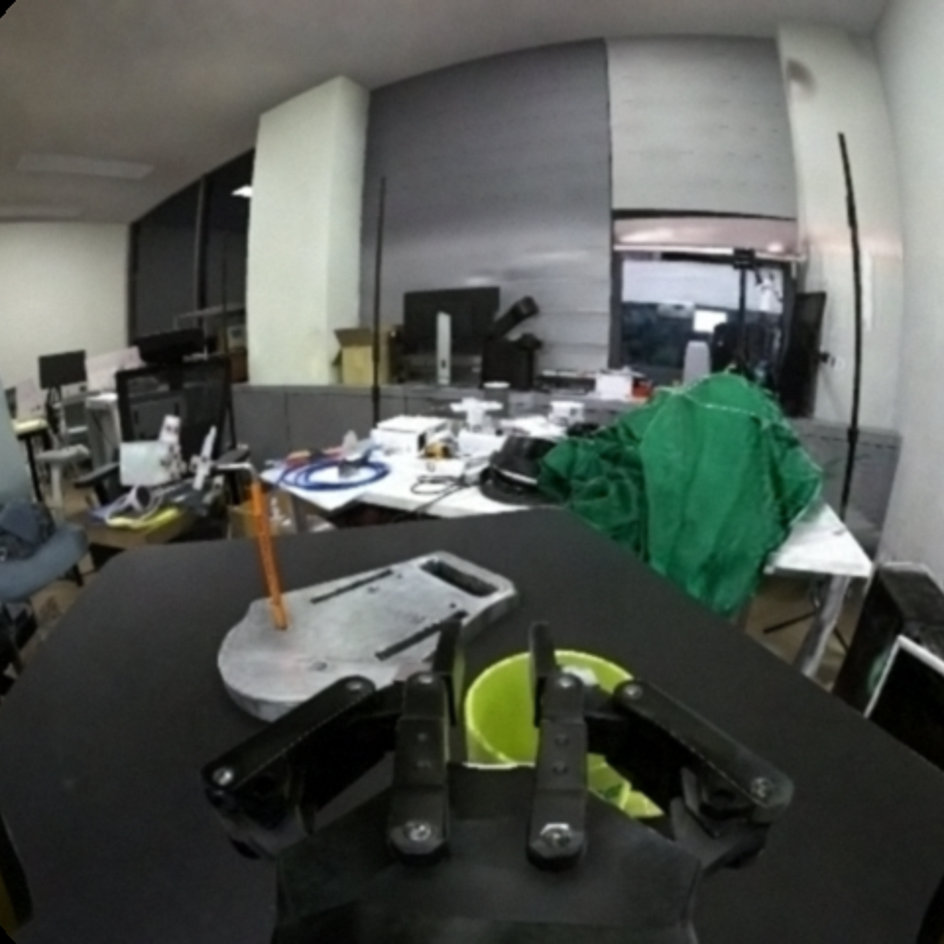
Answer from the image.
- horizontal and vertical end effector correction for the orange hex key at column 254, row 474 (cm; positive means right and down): (-19, -3)
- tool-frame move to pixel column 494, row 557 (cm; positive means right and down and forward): (-1, 11, 38)
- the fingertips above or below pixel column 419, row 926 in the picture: above
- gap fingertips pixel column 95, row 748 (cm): 32
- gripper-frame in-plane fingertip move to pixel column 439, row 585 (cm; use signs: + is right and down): (-6, 10)
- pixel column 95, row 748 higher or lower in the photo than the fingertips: lower
